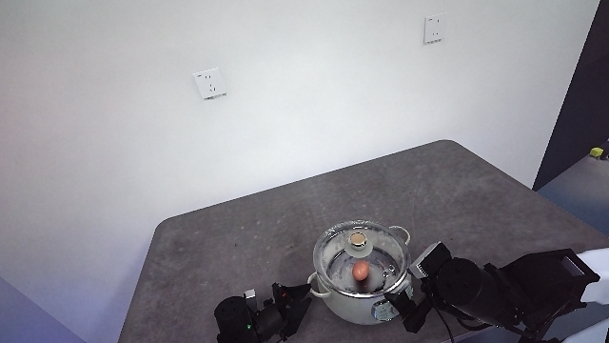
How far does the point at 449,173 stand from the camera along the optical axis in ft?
3.624

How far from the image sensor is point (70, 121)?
916mm

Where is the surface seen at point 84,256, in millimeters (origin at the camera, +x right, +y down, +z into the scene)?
(-954, 369, 1199)

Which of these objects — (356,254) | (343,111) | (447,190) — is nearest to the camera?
(356,254)

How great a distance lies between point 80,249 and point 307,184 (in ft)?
3.295

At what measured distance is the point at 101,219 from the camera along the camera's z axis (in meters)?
1.127

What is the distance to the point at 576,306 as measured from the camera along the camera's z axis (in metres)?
0.328

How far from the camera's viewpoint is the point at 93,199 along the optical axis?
1.075m

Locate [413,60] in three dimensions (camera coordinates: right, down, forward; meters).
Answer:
(0.427, -0.435, 1.086)

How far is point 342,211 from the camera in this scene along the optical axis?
40.76 inches

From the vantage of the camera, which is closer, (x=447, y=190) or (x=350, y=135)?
(x=447, y=190)

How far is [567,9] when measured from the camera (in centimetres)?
112.6

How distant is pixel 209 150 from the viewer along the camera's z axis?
3.546ft

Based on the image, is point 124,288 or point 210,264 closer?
point 210,264

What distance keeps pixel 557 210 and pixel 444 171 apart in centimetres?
35.7

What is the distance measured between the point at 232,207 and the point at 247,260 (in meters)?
0.311

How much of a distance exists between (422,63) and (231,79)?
2.447 feet
